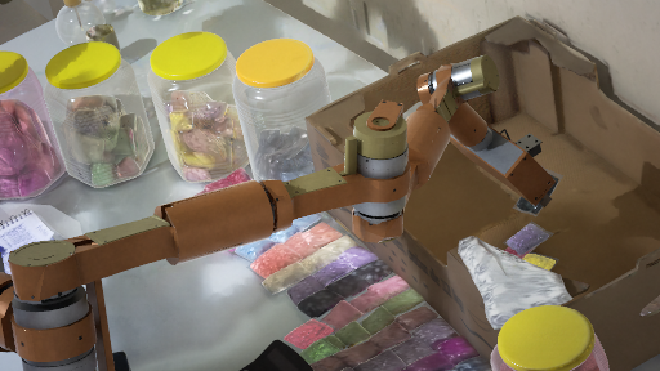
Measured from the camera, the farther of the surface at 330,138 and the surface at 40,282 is the surface at 330,138.
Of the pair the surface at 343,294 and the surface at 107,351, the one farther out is the surface at 343,294.
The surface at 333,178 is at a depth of 2.27 m.
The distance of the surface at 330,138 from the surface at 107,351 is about 0.79 m.
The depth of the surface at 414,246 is 2.79 m.
